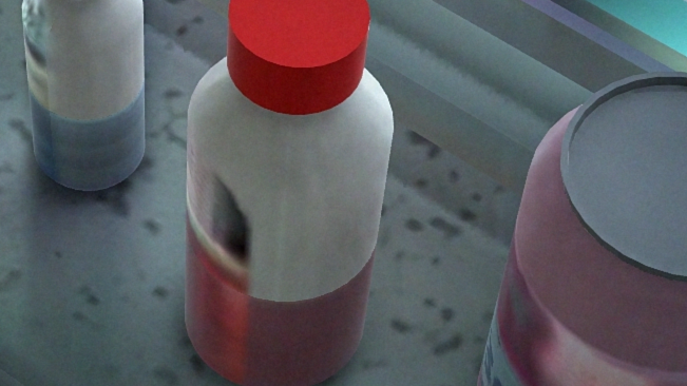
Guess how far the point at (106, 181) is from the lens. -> about 0.543 m
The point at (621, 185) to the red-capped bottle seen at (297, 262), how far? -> about 0.081 m
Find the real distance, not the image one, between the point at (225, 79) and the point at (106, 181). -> about 0.104 m
